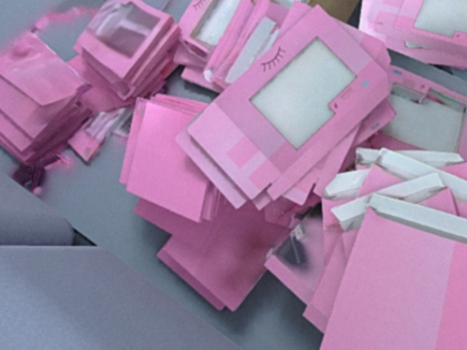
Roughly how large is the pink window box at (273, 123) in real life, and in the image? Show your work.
Real size: about 30.4 cm
Opposite edges: (223, 170), (358, 44)
Apparent size = sqrt((358 - 223)^2 + (170 - 44)^2) = 185 px
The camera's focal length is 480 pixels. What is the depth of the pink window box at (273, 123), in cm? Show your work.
Distance = focal length * real size / apparent size = 480 * 30.4 / 185 = 78.9 cm
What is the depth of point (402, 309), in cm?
62.4
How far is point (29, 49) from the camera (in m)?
1.131
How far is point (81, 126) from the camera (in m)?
1.127
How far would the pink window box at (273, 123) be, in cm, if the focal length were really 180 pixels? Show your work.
Distance = focal length * real size / apparent size = 180 * 30.4 / 185 = 29.6 cm
